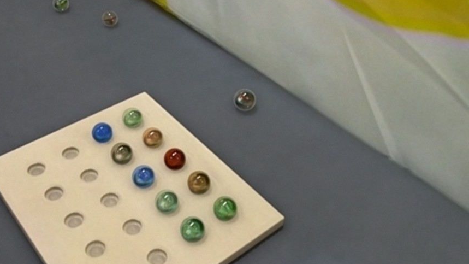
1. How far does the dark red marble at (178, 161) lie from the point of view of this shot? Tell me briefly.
That's 33 cm.
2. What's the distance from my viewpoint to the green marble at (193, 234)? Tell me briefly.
Maybe 29 cm.
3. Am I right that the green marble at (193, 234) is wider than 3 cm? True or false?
false
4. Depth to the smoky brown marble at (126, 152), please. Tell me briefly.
Close to 33 cm.
